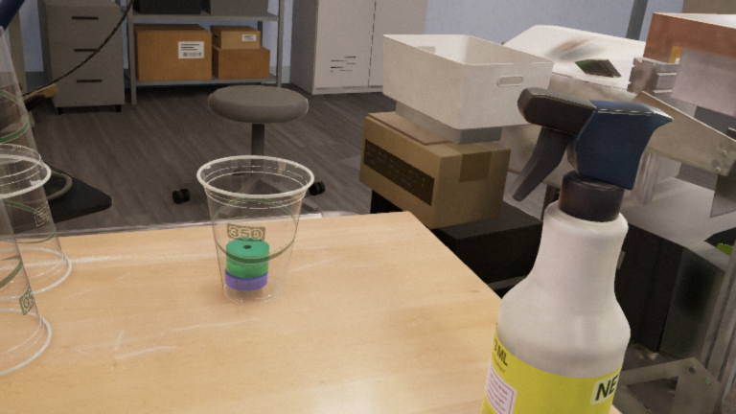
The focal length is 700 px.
Input: how far away is the spray bottle at pixel (532,353) from the clear cup at pixel (245,247)
[cm]
Output: 27.6 cm.
Input: distance from camera to the spray bottle at pixel (532,353) (cm)?
Output: 35.0 cm.
Input: Range to the clear cup at pixel (245,247) (cm)?
Output: 55.6 cm.
Input: In this image, which is closer: the spot at (574,103) or the spot at (207,376)?
Output: The spot at (574,103).
Input: farther from camera: the spot at (582,243) or the spot at (359,345)?
Output: The spot at (359,345).
Input: Compute the norm of the vector from the spot at (582,243) to the spot at (437,314). [cm]
Output: 27.8 cm.
